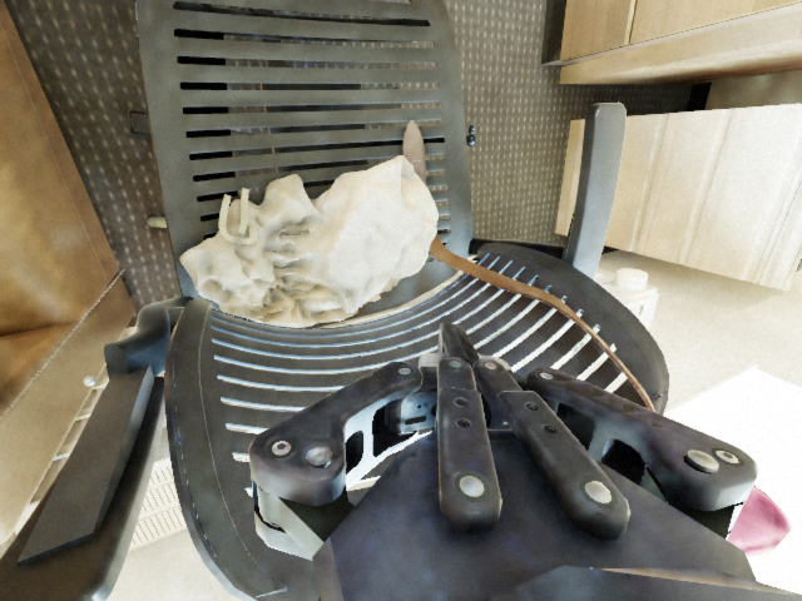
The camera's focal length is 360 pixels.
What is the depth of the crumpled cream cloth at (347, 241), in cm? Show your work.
Actual span ~ 35.0 cm
Edge pixels: (186, 271), (435, 225)
Apparent span = sqrt((435 - 186)**2 + (271 - 225)**2) = 253 px
Distance = focal length * actual span / apparent span = 360 * 35.0 / 253 = 49.8 cm
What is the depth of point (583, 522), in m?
0.068
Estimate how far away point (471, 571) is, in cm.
6.1
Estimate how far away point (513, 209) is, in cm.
121.2
